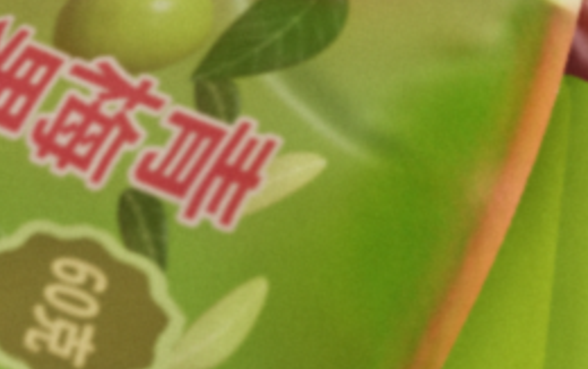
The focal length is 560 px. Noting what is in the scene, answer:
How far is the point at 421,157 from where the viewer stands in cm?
7.9

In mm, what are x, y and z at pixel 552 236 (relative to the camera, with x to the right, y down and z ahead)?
(46, 9, 92)

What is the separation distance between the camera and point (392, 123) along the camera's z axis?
0.263 ft

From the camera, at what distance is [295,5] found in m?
0.09

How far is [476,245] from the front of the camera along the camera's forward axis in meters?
0.07

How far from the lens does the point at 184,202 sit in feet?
0.25

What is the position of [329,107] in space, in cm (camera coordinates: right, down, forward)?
(0.6, -1.0, 8.1)

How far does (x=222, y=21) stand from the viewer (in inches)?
3.41

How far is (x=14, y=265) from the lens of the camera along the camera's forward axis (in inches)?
2.98

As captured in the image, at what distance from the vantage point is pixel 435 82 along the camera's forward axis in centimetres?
8.3

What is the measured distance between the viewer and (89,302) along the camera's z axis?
73mm
